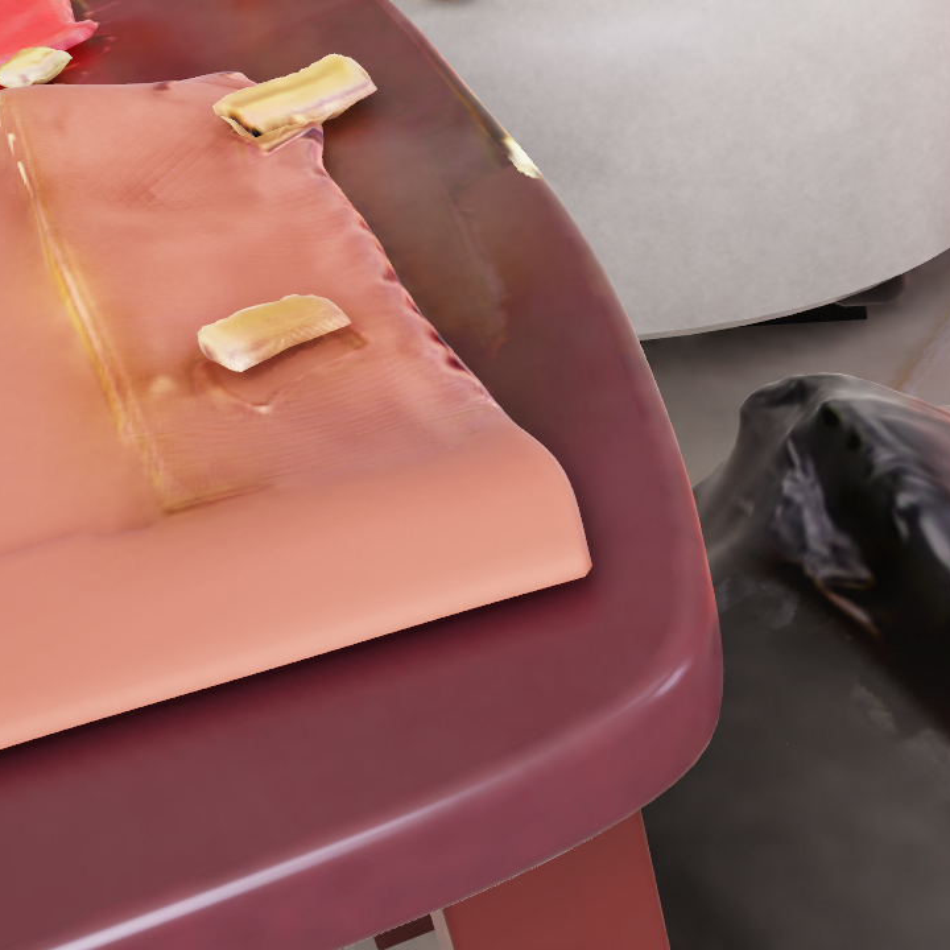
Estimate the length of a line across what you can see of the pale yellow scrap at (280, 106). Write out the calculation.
True size ≈ 3.6 cm
Edge pixels: (232, 125), (366, 73)
Size in pixels = √((366 − 232)² + (125 − 73)²) = 144 px
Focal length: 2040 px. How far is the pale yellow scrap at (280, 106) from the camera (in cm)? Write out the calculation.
Depth = focal length × true size / size in pixels = 2040 × 3.6 / 144 = 51.0 cm
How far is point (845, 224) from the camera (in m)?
1.08
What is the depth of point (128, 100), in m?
0.48
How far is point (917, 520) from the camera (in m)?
0.66
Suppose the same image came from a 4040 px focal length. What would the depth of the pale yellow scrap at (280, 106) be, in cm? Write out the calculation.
Depth = focal length × true size / size in pixels = 4040 × 3.6 / 144 = 101.0 cm
